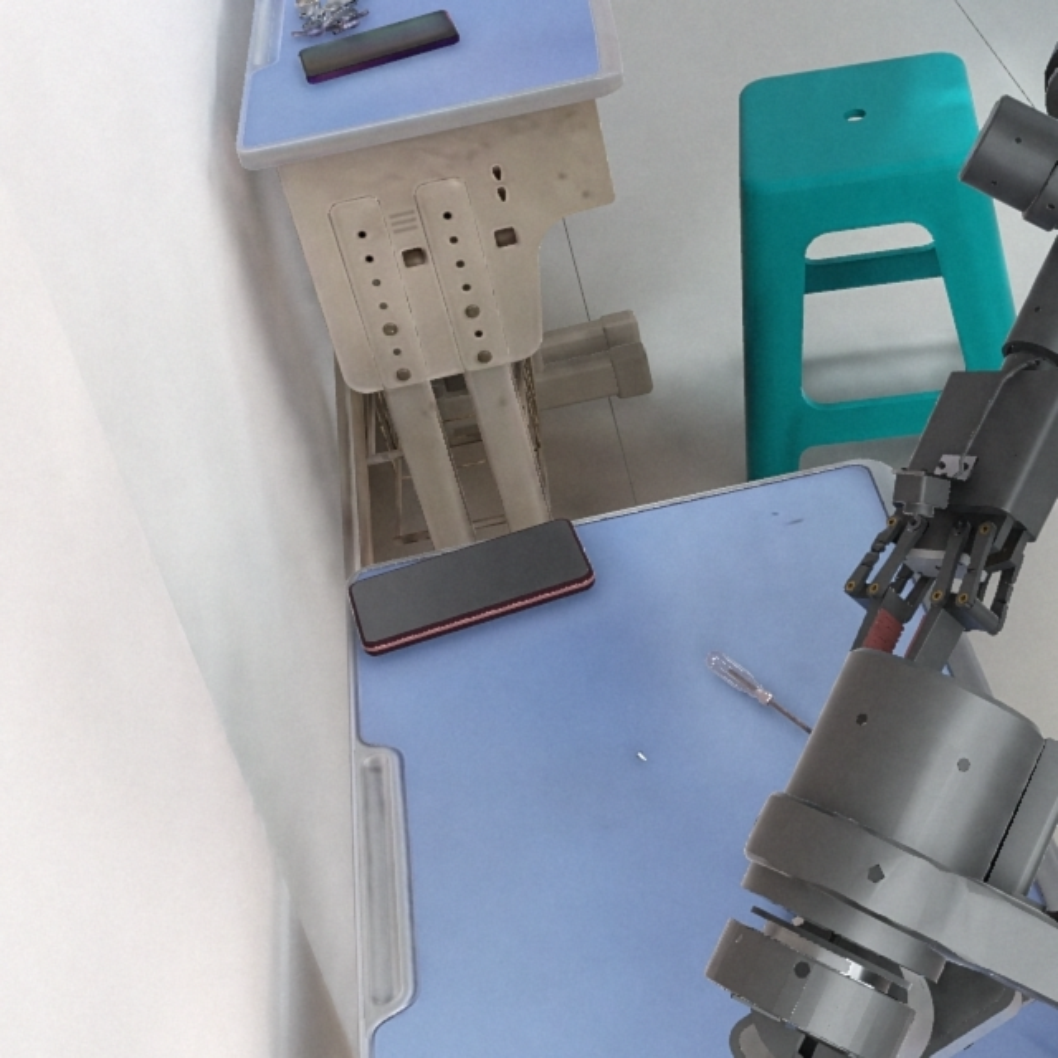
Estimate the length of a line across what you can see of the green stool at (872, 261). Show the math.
Real size ≈ 30.9 cm
Endpoints: (742, 281), (1001, 243)
Apparent size = √((1001 - 742)² + (281 - 243)²) = 262 px
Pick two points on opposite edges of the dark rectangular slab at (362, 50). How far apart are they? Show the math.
Real size ≈ 16.7 cm
Endpoints: (302, 68), (454, 25)
Apparent size = √((454 - 302)² + (68 - 25)²) = 158 px
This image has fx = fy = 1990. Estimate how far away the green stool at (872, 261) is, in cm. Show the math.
Distance from the camera = focal length · real size / apparent size = 1990 · 30.9 / 262 = 234.7 cm
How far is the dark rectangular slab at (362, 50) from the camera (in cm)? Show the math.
Distance from the camera = focal length · real size / apparent size = 1990 · 16.7 / 158 = 210.3 cm
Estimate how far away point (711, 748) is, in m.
1.21
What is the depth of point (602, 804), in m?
1.19
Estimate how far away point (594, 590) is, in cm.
135.0
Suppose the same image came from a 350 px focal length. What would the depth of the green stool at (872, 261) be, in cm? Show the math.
Distance from the camera = focal length · real size / apparent size = 350 · 30.9 / 262 = 41.3 cm
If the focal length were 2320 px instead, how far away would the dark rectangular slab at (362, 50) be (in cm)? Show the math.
Distance from the camera = focal length · real size / apparent size = 2320 · 16.7 / 158 = 245.2 cm
